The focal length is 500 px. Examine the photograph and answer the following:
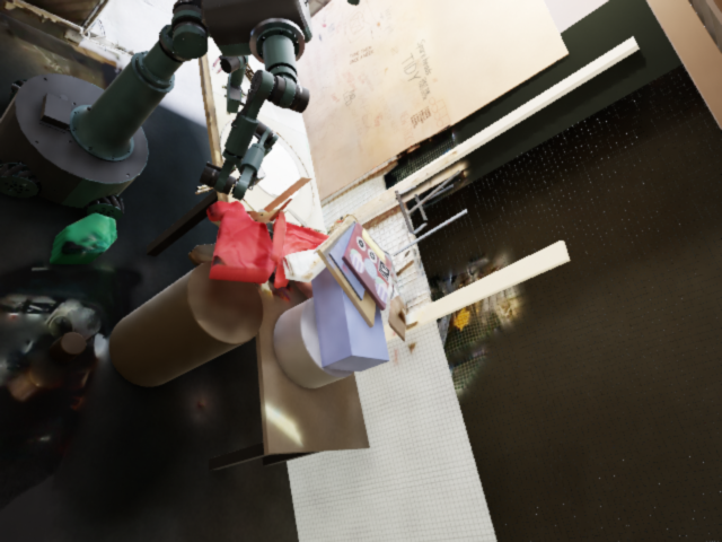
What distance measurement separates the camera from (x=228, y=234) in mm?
1709

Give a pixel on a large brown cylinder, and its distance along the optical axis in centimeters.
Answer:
(179, 315), 166.0 centimeters

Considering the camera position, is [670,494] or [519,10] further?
[519,10]

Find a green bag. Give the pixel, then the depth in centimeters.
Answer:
(86, 241), 195.3 centimeters

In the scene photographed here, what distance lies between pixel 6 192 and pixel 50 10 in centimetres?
91.8

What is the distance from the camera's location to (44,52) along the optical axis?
2253 millimetres

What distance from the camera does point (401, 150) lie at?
2164mm

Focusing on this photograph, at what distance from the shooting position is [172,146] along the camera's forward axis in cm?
260.7

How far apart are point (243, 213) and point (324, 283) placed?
0.39 metres

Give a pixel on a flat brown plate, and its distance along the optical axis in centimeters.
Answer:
[255,216], 184.6 centimeters

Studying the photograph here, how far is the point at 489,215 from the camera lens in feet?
7.12

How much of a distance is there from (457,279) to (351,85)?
41.60 inches

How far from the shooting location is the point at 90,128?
1.89 m

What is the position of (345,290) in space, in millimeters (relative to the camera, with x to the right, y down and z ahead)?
(-55, 72, 1816)

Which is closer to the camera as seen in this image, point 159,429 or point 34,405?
point 34,405

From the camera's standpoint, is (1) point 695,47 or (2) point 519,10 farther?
(2) point 519,10

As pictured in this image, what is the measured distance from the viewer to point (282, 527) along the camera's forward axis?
221.7 cm

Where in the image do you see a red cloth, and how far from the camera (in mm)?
(239,239), 1717 mm

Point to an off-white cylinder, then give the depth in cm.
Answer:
(300, 329), 180.3 cm

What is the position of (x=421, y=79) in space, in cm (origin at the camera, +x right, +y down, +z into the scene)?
(25.8, -81.8, 214.4)

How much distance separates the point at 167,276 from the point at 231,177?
3.085 ft

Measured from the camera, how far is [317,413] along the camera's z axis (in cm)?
191.8
